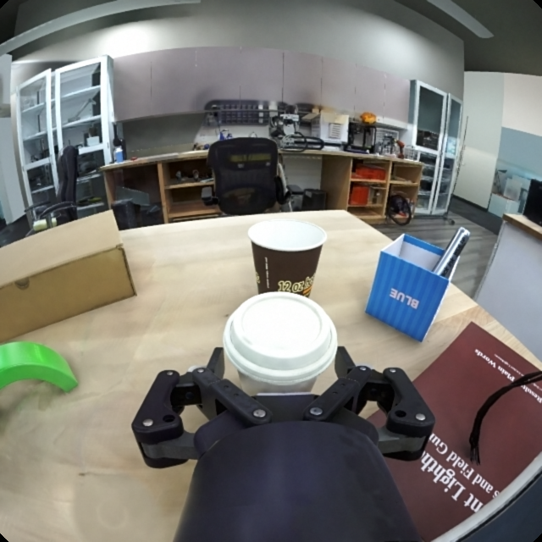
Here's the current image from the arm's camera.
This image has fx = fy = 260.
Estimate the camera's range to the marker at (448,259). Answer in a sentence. Measured from the camera, the marker at (448,259) is 28.0 centimeters away.
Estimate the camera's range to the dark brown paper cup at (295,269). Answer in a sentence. Measured from the camera, the dark brown paper cup at (295,269) is 26.9 centimeters away.
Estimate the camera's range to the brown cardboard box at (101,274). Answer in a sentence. Measured from the camera, the brown cardboard box at (101,274) is 30.8 centimeters away.
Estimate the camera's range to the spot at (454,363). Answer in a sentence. Measured from the camera, the spot at (454,363) is 20.3 centimeters away.
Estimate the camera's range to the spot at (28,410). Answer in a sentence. Measured from the camera, the spot at (28,410) is 16.3 centimeters away.
